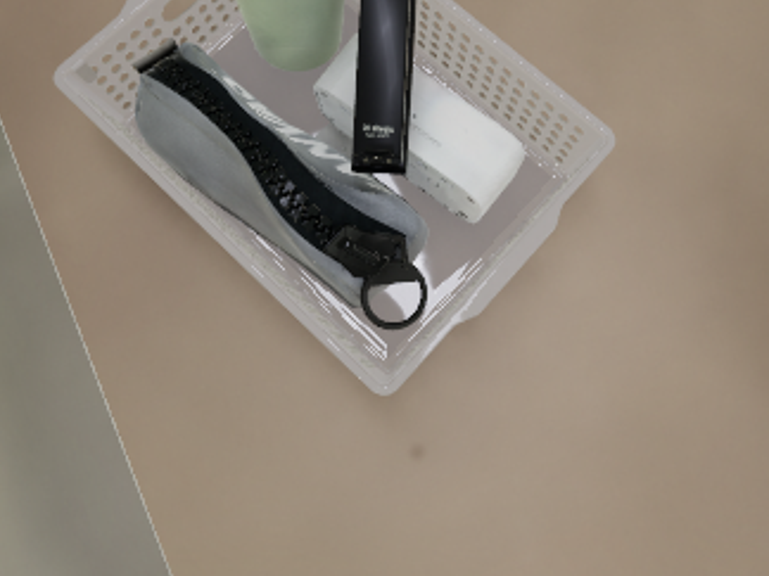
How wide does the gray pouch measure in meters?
0.076 m
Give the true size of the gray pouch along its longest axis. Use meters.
0.229 m
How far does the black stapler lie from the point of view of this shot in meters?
0.370 m
